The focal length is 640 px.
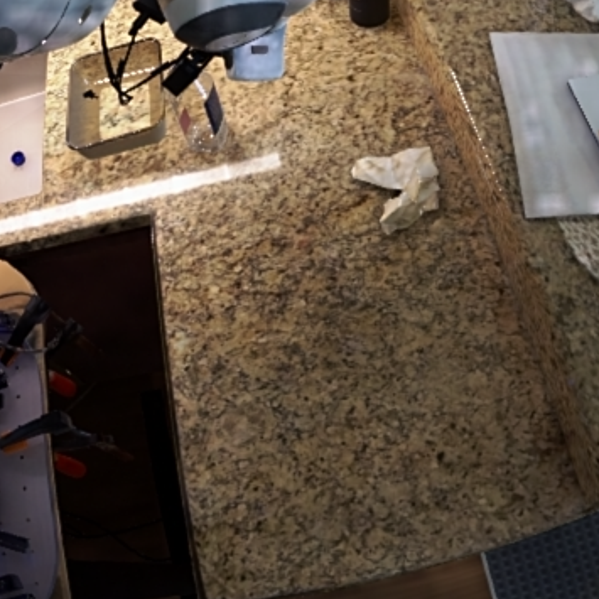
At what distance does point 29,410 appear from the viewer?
77.3cm

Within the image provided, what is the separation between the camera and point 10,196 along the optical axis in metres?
1.166

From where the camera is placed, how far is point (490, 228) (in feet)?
2.871

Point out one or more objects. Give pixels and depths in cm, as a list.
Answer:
- clear plastic bottle (188, 107): 87.2 cm
- white sheet (552, 132): 77.8 cm

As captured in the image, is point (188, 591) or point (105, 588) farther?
point (188, 591)

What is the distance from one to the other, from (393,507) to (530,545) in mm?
922

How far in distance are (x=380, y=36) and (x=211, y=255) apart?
0.490m

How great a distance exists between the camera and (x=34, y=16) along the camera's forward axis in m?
0.304

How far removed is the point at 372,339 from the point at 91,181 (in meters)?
0.511

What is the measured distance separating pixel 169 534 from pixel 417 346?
0.969 m

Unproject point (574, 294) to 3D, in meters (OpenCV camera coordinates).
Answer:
(0.318, 0.003, 0.702)

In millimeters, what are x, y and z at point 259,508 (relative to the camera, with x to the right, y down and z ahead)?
(-49, 259, 766)

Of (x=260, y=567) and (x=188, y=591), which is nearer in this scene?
(x=260, y=567)

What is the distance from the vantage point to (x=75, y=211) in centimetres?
96.4

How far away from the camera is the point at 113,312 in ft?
4.188

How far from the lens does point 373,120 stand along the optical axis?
38.14 inches

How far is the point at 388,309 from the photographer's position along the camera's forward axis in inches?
33.37

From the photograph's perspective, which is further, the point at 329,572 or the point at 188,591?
the point at 188,591
